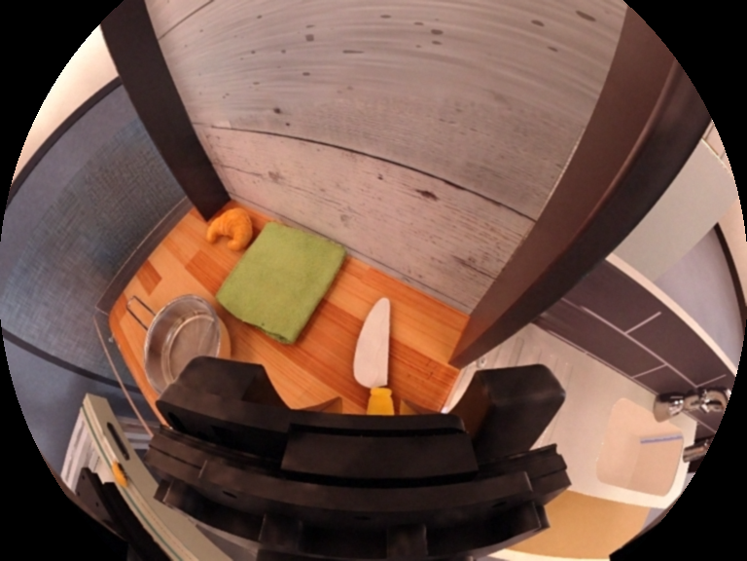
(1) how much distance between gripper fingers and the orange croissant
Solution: 229 millimeters
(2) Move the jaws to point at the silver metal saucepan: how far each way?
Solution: Left by 201 millimeters, up by 7 millimeters
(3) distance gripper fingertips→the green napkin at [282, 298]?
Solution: 119 millimeters
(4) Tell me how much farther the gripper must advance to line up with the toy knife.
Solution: 38 millimeters
